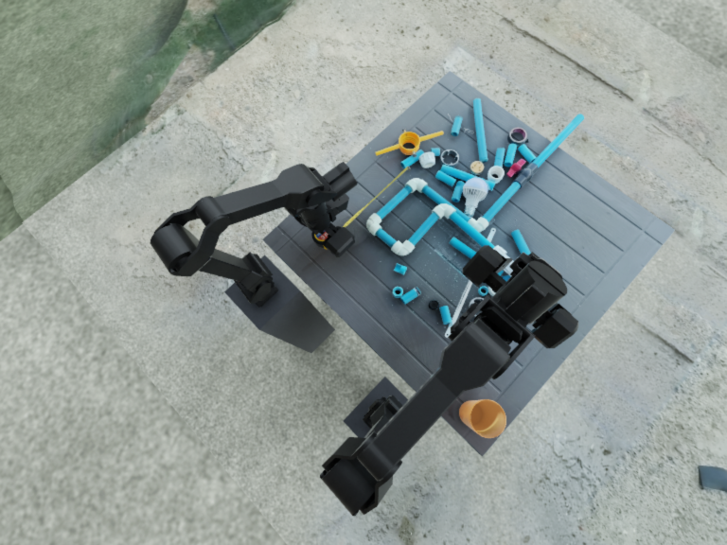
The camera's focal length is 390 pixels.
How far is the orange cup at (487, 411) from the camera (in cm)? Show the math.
Physical span ~ 7.3 cm
Endpoints: (471, 428), (497, 403)
Span in pixels = sqrt((497 - 471)**2 + (428 - 403)**2) = 36 px
Distance = focal length * physical span / span in pixels = 390 * 7.3 / 36 = 79.1 cm
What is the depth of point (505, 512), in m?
1.475
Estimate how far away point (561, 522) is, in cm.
145.8
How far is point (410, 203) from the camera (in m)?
1.035
